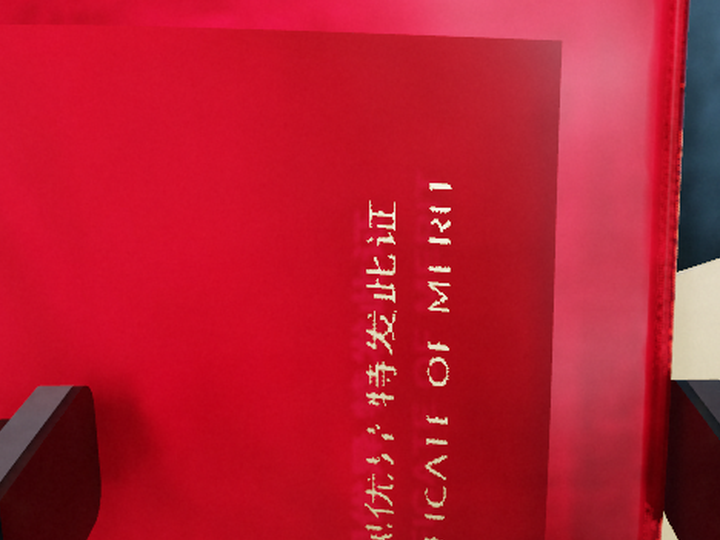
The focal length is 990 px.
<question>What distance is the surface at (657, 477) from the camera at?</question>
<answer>0.145 m</answer>
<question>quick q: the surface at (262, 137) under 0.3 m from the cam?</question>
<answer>yes</answer>
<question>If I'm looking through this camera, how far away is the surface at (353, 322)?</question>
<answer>0.149 m</answer>
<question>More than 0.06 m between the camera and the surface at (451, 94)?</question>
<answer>yes</answer>
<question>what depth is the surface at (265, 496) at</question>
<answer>0.157 m</answer>
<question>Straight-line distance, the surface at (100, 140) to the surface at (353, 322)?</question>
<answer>0.047 m</answer>
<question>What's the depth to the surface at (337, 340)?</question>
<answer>0.150 m</answer>
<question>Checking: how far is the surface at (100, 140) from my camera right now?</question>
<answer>0.152 m</answer>
